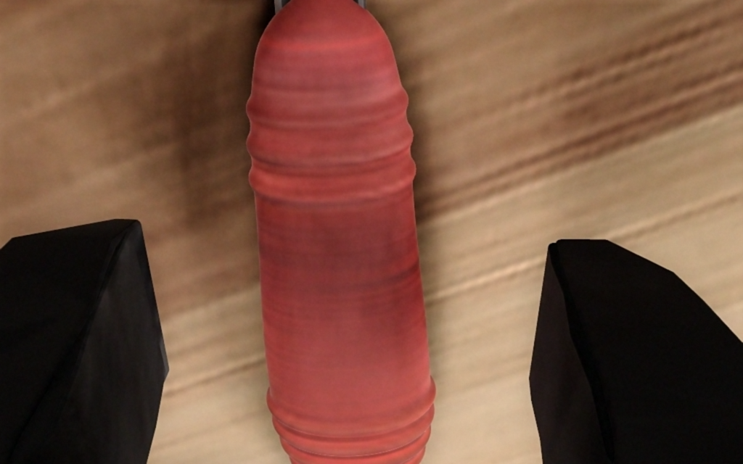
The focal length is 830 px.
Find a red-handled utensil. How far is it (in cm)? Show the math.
Pixel: (361, 351)
Endpoints: (257, 239), (415, 226)
Size in the image = √((415 − 257)² + (239 − 226)²) = 159 px
Real size ≈ 1.8 cm
Distance = focal length × real size ÷ size in the image = 830 × 1.8 ÷ 159 = 9.4 cm
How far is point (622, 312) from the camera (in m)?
0.076
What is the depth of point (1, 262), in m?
0.079
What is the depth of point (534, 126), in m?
0.102
